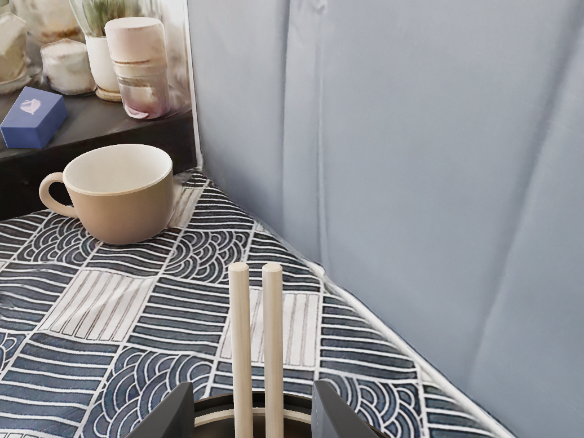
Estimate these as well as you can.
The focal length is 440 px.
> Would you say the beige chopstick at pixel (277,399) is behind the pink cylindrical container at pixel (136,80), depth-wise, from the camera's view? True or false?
False
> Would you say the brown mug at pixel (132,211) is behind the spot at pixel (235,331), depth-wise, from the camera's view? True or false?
True
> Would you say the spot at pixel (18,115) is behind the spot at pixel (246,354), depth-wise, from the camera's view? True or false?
True
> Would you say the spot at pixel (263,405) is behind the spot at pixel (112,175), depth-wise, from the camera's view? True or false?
False
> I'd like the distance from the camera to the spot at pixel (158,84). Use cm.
51.5 centimeters
